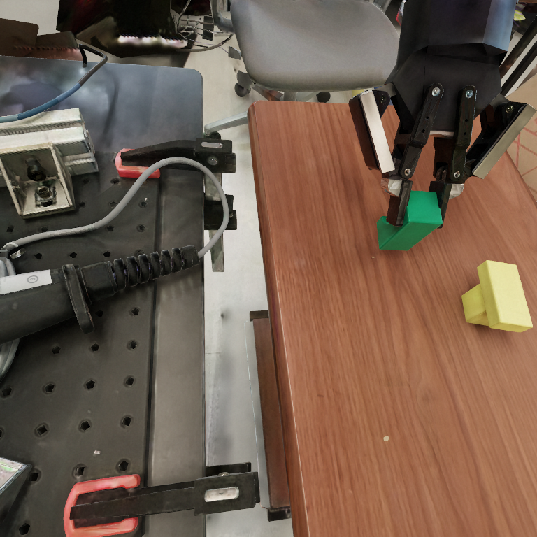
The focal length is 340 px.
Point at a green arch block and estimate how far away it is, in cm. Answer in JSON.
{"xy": [420, 207], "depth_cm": 28.1}
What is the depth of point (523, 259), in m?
0.38
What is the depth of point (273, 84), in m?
0.90
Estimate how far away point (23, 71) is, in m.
0.38
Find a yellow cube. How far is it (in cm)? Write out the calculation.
Position in the image: (477, 314)
Opposite edges: (470, 289), (477, 324)
Apparent size = √((477 - 470)² + (324 - 289)²) = 36 px
Real size ≈ 3.3 cm
Distance from the camera = focal length × real size / apparent size = 340 × 3.3 / 36 = 31.2 cm
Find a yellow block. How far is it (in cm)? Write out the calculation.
Position in the image: (492, 274)
Opposite edges: (494, 261), (512, 331)
Apparent size = √((512 - 494)² + (331 - 261)²) = 72 px
Real size ≈ 6.3 cm
Distance from the camera = focal length × real size / apparent size = 340 × 6.3 / 72 = 29.8 cm
